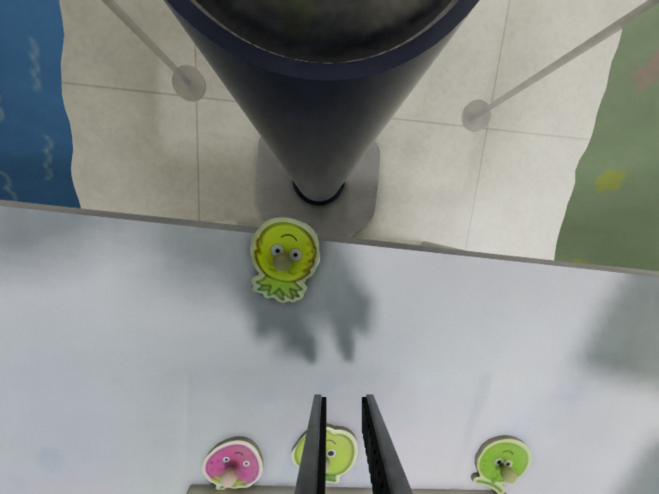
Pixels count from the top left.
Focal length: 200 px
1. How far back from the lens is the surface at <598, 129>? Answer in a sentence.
The surface at <598, 129> sits 17 inches from the camera.
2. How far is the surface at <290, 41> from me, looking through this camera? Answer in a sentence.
The surface at <290, 41> is at a depth of 3 inches.
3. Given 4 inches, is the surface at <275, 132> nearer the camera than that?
no
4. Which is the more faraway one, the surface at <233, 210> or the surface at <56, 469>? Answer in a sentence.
Comparing the surface at <56, 469> and the surface at <233, 210>, the more distant object is the surface at <233, 210>.
